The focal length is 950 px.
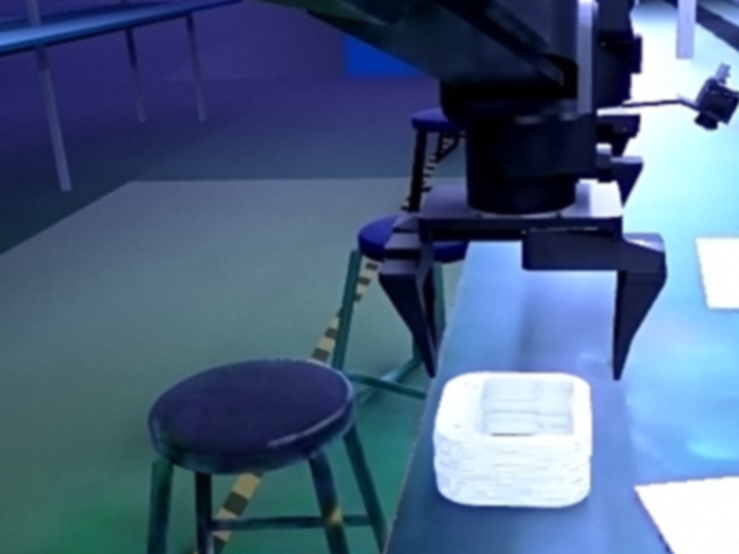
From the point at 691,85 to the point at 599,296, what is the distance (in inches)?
47.83

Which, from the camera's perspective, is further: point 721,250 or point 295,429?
point 295,429

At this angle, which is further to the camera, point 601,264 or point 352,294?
point 352,294

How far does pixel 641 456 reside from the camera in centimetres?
55.4

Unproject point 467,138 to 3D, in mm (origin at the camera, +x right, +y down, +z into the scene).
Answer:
(49, -69, 478)

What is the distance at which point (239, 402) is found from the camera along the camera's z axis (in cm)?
137.7

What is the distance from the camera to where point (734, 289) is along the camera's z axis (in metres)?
0.791

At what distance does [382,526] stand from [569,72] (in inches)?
52.49

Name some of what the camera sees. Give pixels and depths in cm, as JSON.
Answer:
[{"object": "stool", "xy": [244, 411], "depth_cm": 134.9}]

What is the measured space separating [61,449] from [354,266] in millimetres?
811

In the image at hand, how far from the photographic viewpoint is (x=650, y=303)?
1.545ft

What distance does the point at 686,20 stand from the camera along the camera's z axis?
2214 mm

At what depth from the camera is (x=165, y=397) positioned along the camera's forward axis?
1.420 meters

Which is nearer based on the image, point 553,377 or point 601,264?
point 601,264

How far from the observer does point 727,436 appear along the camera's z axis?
56.8 centimetres

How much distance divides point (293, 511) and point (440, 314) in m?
0.509

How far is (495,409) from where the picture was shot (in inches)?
23.12

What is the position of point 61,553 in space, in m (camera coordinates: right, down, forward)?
(-0.590, 0.532, 1.858)
